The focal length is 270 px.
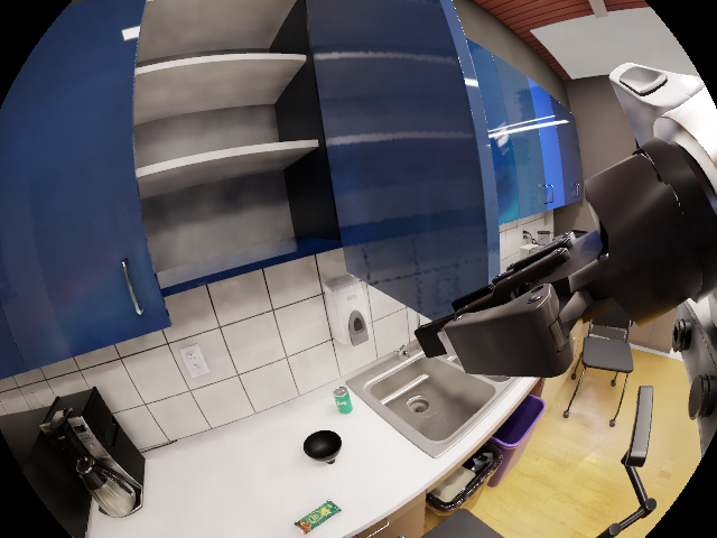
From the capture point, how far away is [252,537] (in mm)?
417

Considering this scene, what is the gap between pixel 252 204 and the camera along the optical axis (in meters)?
0.822

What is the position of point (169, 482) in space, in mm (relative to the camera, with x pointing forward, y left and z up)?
(550, 640, -723)

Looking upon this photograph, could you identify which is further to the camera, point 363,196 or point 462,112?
point 363,196

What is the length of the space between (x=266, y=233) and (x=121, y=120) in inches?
23.05

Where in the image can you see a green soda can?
[343, 393]

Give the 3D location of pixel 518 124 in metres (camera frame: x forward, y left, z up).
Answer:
(1.030, -0.779, 0.702)

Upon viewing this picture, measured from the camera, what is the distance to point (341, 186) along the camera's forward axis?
1.777ft

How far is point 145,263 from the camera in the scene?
40.1 centimetres

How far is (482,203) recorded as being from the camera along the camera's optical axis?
0.219m

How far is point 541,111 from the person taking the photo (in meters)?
1.212

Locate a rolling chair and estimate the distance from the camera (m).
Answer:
[597,360], 1.237 m

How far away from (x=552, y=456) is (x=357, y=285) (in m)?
1.677

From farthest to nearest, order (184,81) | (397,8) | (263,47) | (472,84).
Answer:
1. (263,47)
2. (184,81)
3. (397,8)
4. (472,84)

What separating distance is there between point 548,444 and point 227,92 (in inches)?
95.18

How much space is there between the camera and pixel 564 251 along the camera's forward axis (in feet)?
0.322

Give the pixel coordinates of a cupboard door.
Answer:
(530, 202)

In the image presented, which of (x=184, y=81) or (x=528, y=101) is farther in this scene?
(x=528, y=101)

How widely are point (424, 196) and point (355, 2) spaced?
34.9cm

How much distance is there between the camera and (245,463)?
0.683 metres
